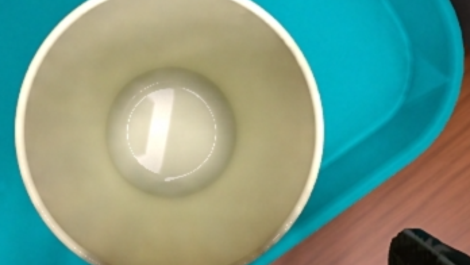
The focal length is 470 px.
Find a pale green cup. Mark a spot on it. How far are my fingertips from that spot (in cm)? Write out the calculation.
Where the fingertips would meet: pixel (182, 248), depth ~ 10.2 cm
Pale green cup: pixel (178, 184), depth ~ 19.7 cm
Forward = object depth - fingertip depth = 19.7 - 10.2 = 9.5 cm
Right of the fingertips ~ -0.6 cm
Down from the fingertips ~ -0.5 cm
Total distance = sqrt(forward**2 + right**2 + down**2) = sqrt(9.5**2 + (-0.6)**2 + (-0.5)**2) = 9.5 cm
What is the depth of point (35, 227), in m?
0.197
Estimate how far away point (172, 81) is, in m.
0.196
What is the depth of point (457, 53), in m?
0.196
